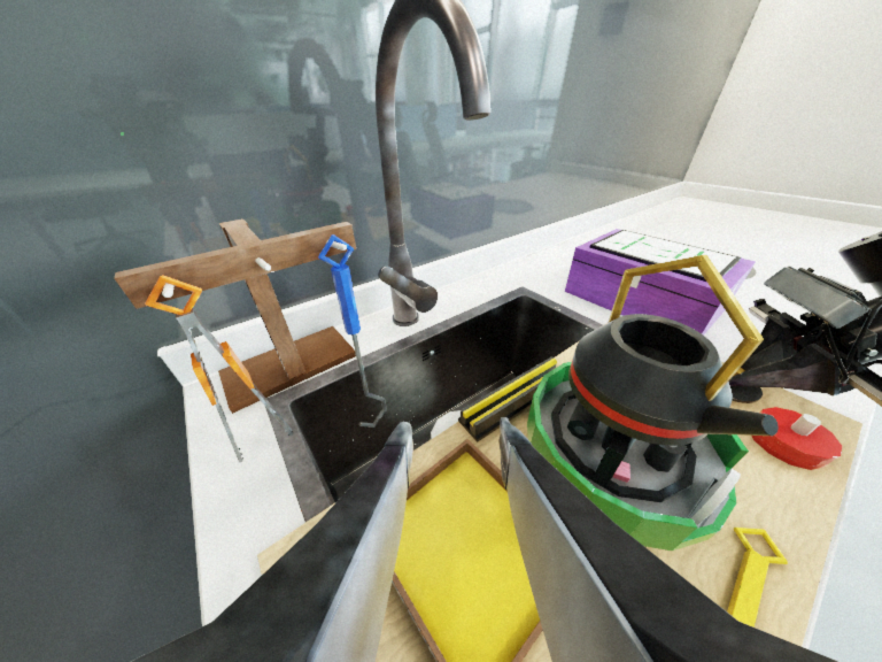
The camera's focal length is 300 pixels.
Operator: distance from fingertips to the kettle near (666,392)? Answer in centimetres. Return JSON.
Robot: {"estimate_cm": 16.1}
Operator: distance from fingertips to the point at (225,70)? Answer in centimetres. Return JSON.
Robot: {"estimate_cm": 44.0}
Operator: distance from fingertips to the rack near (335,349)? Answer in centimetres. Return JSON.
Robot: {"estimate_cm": 39.6}
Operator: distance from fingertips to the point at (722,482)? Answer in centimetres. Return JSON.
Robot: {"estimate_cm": 23.1}
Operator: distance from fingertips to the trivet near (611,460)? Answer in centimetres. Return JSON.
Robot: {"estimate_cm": 17.8}
